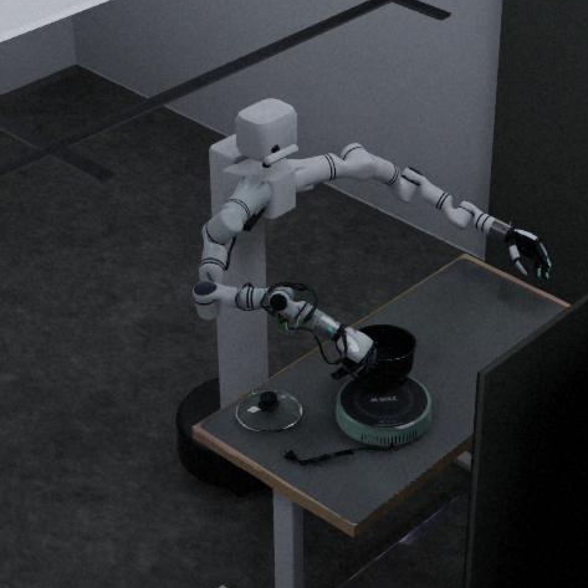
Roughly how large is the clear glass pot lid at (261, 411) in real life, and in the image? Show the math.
Real span ≈ 19.1 cm
Edge pixels: (235, 411), (302, 411)
Span in the image = 302 - 235 = 67 px
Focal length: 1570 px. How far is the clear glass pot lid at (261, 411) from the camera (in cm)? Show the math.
Depth = focal length · real span / span in the image = 1570 · 19.1 / 67 = 447.6 cm
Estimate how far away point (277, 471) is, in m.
4.289
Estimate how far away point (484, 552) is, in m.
2.934
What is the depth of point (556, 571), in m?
3.234
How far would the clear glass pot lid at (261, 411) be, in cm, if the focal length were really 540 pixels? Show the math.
Depth = focal length · real span / span in the image = 540 · 19.1 / 67 = 153.9 cm
